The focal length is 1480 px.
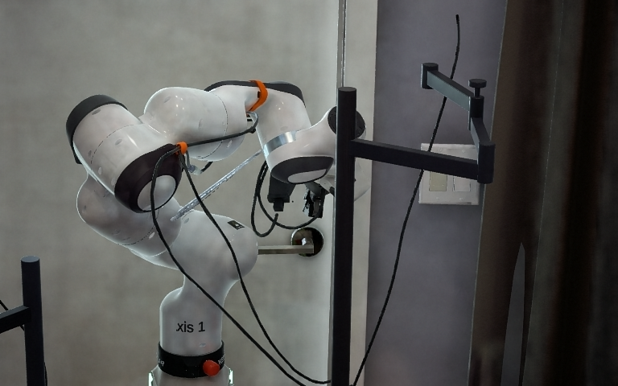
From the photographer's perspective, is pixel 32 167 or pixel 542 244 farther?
pixel 32 167

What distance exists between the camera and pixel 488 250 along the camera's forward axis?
2.887m

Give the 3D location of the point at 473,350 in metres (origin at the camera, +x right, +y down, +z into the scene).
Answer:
(0.327, 0.313, 2.935)

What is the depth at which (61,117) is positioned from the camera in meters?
2.998

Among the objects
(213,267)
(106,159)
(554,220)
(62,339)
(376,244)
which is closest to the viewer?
(106,159)

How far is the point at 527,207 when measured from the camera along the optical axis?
289.1 cm

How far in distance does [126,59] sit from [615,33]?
3.165ft

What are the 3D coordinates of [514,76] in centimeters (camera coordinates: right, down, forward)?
(38.9, -22.0, 279.4)

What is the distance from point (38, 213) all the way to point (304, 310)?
1.966 ft

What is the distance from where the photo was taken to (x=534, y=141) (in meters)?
2.848

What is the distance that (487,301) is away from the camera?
2.928m

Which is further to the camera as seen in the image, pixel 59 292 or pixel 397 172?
pixel 59 292

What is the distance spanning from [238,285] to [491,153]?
43.76 inches

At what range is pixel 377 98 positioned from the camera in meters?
2.843

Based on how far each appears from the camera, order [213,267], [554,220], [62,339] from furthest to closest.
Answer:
[62,339]
[554,220]
[213,267]

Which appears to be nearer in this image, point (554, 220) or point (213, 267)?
point (213, 267)

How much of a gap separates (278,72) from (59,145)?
1.555ft

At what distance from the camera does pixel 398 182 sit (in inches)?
113.77

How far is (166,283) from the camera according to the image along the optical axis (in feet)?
10.247

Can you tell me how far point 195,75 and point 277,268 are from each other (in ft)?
1.487

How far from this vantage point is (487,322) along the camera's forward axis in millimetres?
2944

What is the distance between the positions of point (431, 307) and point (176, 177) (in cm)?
87.5

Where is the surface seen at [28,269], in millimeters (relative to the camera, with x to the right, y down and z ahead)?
(-443, 121, 2331)
